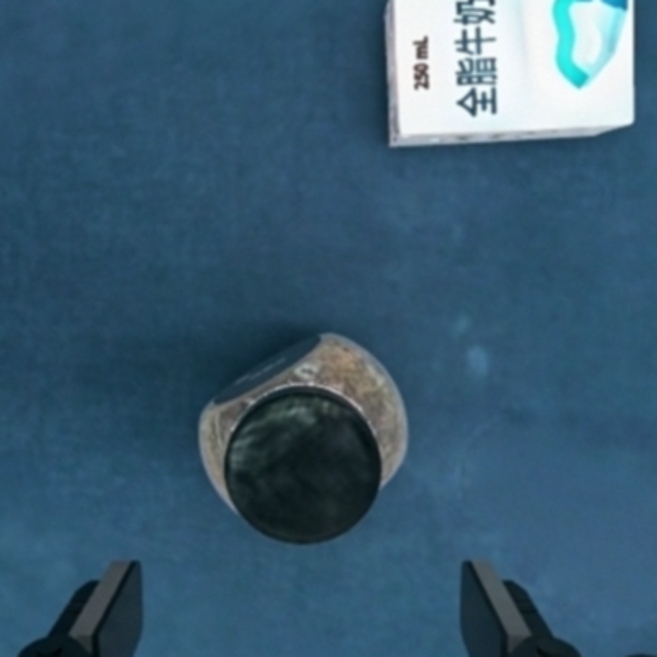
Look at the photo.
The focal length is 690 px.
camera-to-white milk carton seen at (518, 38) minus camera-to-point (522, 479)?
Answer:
Approx. -0.074 metres.
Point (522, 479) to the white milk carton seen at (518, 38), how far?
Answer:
Approx. 0.222 metres.
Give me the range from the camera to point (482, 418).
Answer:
Approx. 0.372 metres.
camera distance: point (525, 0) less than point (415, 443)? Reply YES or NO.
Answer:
YES.
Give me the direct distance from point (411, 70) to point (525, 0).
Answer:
Approx. 0.056 metres.
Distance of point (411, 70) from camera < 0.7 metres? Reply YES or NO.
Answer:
YES.
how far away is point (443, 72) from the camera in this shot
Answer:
Approx. 0.305 metres.
